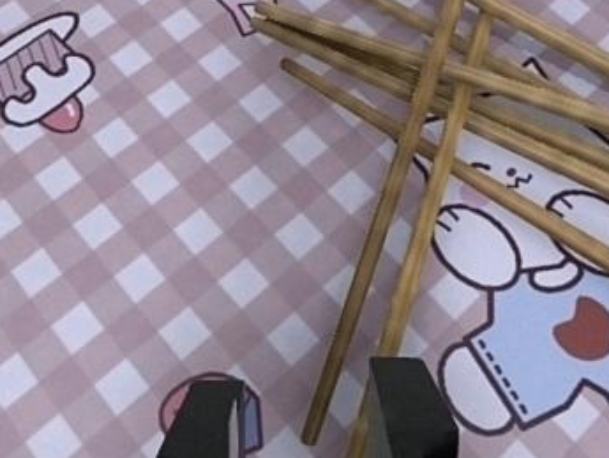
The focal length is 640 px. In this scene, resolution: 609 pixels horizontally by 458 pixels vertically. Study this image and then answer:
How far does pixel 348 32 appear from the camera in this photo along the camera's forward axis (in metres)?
0.228

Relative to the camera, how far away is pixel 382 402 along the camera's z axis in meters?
0.076

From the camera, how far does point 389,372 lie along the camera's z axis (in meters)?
0.084

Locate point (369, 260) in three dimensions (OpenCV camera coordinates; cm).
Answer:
(2.1, 1.0, 20.3)

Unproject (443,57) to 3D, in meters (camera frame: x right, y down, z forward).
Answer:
(0.048, -0.059, 0.217)

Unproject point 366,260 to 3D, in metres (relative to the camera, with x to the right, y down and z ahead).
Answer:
(0.020, 0.010, 0.203)

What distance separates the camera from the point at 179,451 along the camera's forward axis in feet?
0.238

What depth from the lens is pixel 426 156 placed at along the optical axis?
22.8cm

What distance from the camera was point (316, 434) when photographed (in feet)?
0.636

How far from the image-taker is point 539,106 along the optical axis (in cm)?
22.1

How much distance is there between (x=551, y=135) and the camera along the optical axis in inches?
8.96

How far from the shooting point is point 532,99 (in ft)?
0.719
